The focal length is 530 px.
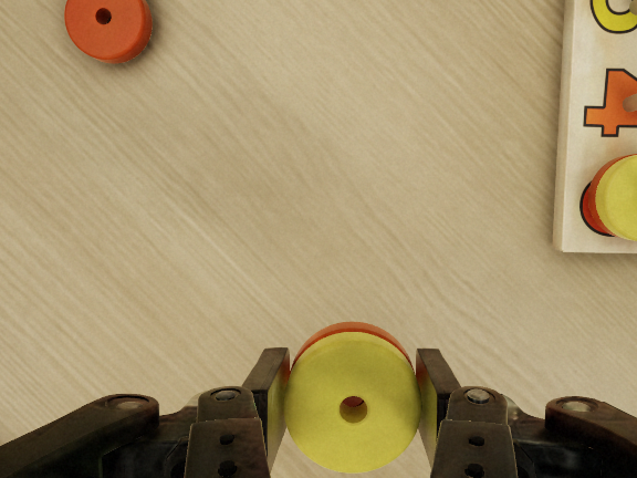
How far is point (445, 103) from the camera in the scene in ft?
0.804

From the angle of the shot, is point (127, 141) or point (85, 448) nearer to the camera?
point (85, 448)

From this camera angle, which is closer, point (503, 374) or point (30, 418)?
point (503, 374)

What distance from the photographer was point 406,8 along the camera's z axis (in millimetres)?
243

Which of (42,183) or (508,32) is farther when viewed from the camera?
(42,183)

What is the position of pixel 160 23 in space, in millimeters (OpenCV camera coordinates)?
(-74, -102, 254)

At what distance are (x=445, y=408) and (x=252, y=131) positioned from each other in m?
0.174

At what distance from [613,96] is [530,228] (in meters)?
0.068

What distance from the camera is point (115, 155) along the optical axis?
0.261 m

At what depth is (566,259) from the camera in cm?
24.6

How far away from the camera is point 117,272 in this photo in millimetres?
266

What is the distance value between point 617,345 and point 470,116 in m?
0.132

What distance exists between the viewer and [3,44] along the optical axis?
0.856 ft

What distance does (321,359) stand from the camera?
13.7 cm

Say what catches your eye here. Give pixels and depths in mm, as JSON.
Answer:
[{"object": "yellow ring", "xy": [311, 377], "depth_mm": 138}]

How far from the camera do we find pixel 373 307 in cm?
25.6

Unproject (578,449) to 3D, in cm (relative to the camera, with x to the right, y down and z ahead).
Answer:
(4.9, 4.0, 9.6)

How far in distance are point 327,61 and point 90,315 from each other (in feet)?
0.559
